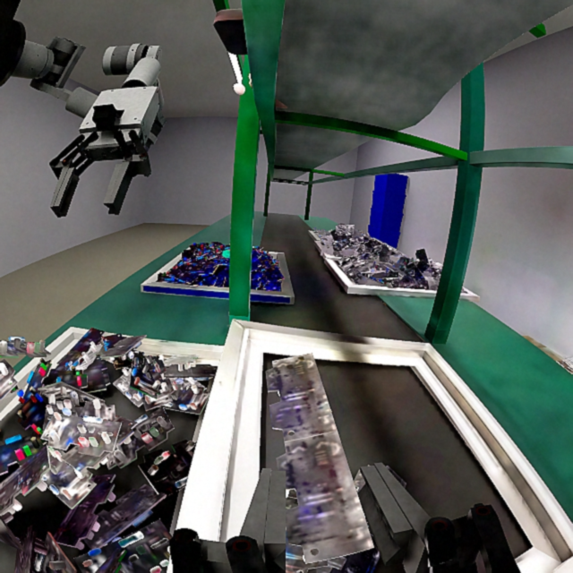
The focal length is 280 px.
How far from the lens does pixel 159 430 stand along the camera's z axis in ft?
0.702

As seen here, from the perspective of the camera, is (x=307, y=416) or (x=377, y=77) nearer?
(x=307, y=416)

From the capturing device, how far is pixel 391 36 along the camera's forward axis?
0.143m

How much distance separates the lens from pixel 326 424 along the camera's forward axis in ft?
0.535

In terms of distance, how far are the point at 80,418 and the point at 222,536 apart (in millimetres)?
161

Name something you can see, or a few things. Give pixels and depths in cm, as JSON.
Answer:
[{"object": "stepped strip", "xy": [299, 381], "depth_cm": 20.0}, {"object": "tray", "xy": [329, 263], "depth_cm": 101.6}]

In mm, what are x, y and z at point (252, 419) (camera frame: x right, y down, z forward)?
(-37, 146, 289)

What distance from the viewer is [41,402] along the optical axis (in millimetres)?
205

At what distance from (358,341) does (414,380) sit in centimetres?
11.7

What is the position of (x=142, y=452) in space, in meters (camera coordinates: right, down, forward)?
(-0.148, 0.171, 0.233)

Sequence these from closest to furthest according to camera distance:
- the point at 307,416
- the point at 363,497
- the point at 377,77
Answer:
the point at 363,497
the point at 307,416
the point at 377,77

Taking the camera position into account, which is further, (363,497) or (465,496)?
(465,496)

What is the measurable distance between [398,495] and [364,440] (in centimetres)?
22.8

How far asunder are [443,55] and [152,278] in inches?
28.71

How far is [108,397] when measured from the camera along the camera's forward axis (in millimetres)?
286

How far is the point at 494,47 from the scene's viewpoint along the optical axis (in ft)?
0.357

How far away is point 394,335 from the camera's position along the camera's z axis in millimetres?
569

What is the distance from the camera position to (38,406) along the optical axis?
0.656 feet
